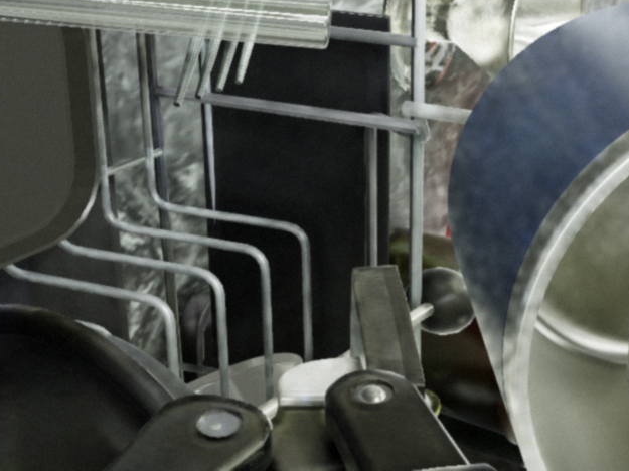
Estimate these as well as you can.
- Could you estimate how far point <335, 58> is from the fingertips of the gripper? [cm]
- About 18.1 cm.
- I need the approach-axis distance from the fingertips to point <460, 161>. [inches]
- About 2.4 in.
